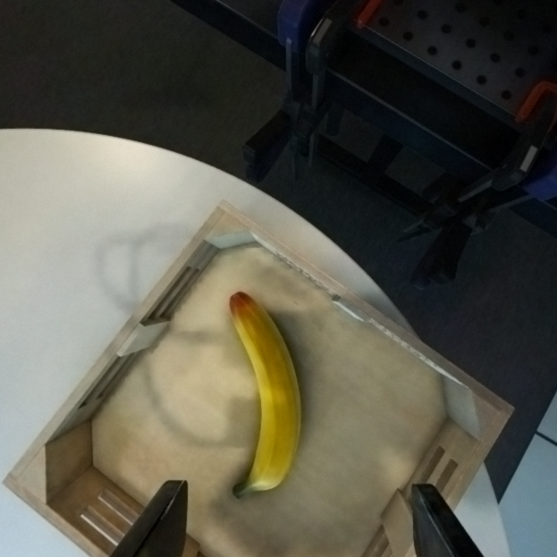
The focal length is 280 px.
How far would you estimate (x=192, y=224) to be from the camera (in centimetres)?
30.0

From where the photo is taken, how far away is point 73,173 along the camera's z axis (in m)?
0.31

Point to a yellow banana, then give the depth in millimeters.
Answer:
(269, 363), 248 millimeters

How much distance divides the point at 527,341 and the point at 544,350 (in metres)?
0.07

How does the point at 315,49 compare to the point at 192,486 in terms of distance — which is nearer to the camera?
the point at 315,49

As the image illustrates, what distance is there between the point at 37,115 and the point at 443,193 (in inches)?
59.97

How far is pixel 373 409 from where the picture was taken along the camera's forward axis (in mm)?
273

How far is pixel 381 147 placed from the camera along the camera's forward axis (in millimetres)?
690

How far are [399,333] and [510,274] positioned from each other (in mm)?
1085

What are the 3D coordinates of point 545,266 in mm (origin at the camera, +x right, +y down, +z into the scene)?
(1023, -46, 963)

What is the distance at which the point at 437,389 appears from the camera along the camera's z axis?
268mm

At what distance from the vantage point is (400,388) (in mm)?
271

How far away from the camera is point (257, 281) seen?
287mm

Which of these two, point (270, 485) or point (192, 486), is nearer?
point (270, 485)

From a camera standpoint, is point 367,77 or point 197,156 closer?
point 367,77

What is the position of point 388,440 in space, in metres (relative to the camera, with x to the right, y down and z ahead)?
(0.109, 0.155, 0.270)

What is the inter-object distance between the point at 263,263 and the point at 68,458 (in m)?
0.24

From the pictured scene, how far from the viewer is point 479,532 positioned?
26.4 cm
